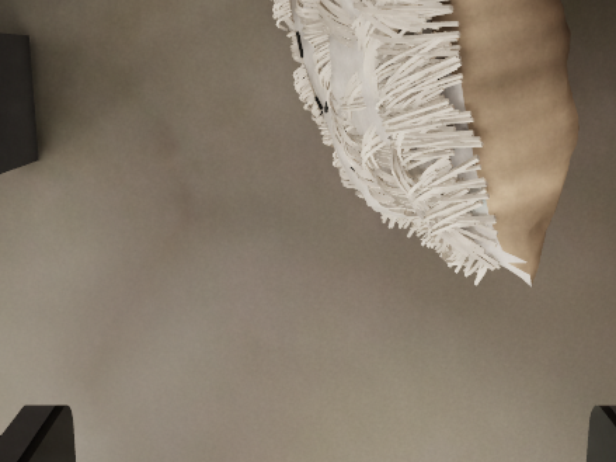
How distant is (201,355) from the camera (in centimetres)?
110.0

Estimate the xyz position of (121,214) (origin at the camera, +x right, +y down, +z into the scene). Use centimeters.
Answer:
(-21.8, -1.9, 107.0)

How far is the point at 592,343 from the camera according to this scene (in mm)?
1093

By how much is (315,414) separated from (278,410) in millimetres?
45

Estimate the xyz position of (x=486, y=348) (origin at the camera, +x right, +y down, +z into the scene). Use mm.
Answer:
(214, 142, 1095)

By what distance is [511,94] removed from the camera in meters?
0.63

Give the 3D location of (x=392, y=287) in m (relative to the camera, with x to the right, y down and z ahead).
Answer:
(0.100, 0.067, 1.083)

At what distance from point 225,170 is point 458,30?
19.24 inches

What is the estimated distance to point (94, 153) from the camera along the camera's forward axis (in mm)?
1058

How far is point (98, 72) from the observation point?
104.1cm

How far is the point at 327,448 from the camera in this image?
1120mm

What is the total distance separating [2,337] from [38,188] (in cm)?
18.8

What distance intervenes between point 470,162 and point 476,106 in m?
0.04

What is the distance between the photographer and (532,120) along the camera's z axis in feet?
2.10

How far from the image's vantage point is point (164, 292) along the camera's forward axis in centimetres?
108.7

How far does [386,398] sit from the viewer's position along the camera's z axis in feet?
3.63

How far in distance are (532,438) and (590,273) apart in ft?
0.71

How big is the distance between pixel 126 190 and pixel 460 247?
495 millimetres
